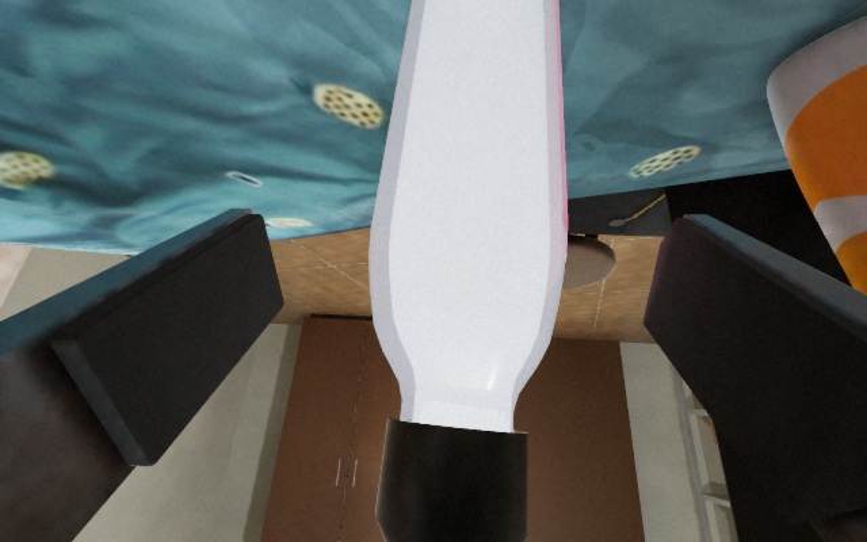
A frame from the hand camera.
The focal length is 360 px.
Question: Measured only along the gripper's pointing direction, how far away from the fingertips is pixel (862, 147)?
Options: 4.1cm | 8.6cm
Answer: 8.6cm

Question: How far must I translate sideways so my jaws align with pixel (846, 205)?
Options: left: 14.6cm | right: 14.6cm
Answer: right: 14.6cm

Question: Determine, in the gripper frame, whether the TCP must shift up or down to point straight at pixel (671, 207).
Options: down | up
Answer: down

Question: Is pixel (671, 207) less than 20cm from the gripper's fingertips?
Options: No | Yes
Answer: No

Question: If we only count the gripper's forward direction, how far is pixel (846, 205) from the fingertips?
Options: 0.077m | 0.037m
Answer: 0.077m

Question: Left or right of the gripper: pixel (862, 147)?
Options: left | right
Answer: right

